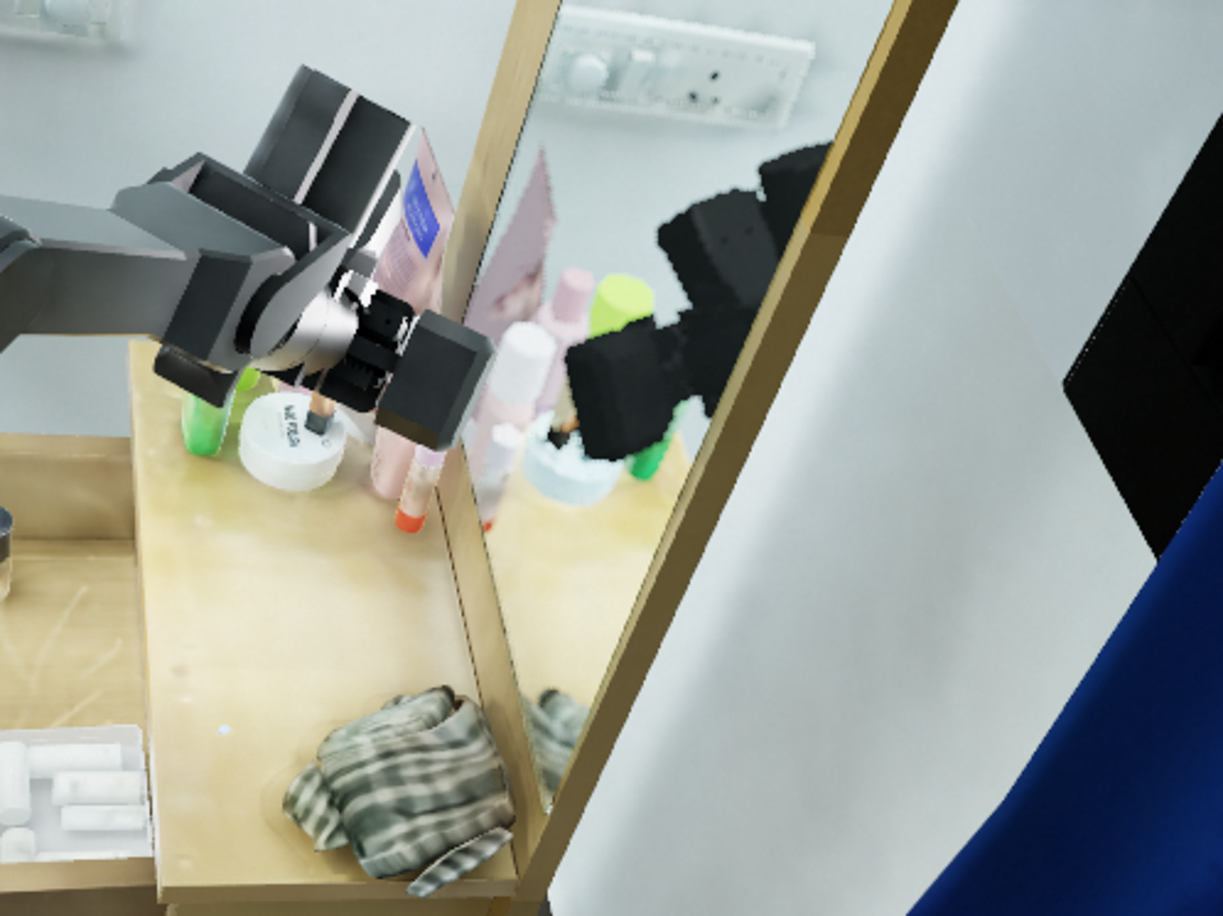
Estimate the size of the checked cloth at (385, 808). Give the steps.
True size ≈ 10.3 cm
Endpoints: (315, 851), (495, 743)
Size in pixels = √((495 - 315)² + (851 - 743)²) = 210 px
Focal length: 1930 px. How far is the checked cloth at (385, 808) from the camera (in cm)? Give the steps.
Depth = focal length · true size / size in pixels = 1930 · 10.3 / 210 = 94.7 cm
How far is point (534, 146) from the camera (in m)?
0.97
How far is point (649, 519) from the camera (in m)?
0.80
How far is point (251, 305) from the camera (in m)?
0.76
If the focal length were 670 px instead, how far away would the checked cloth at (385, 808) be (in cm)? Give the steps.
Depth = focal length · true size / size in pixels = 670 · 10.3 / 210 = 32.9 cm
